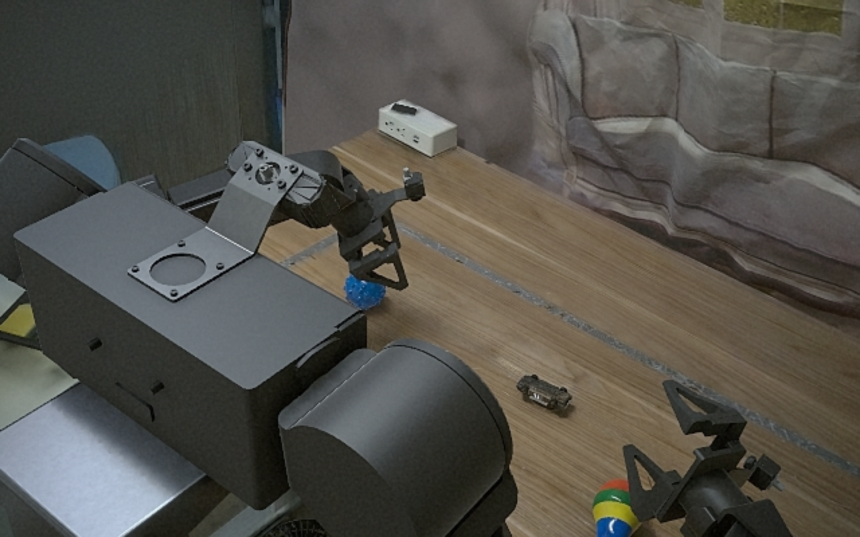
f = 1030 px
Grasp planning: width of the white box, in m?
Roughly 0.08 meters.

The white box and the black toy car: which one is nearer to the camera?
The black toy car sits closer.

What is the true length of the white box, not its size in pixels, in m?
Approximately 0.16 meters.

